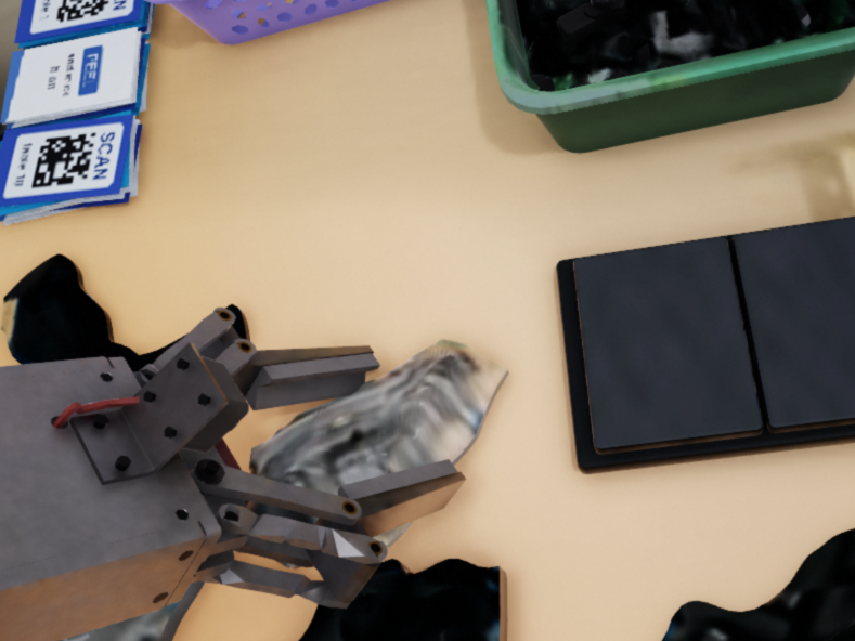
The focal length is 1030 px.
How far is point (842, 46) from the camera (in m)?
0.43
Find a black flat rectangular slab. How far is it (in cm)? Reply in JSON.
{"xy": [644, 387], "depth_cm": 43.1}
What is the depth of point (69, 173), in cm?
55.2
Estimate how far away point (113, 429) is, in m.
0.34
